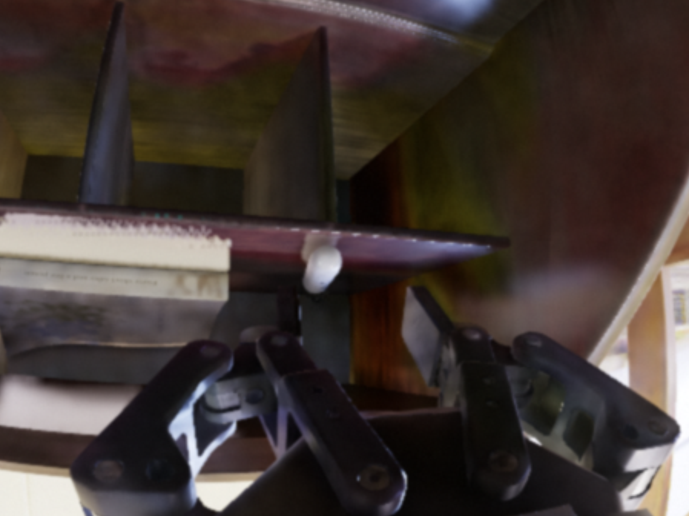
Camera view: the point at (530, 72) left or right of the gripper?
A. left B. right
B. right
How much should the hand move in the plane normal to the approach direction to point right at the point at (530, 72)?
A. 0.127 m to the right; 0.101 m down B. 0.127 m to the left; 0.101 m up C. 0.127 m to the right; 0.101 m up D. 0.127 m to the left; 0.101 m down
C. 0.127 m to the right; 0.101 m up
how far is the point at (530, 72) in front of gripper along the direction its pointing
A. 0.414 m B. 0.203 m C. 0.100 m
C. 0.100 m
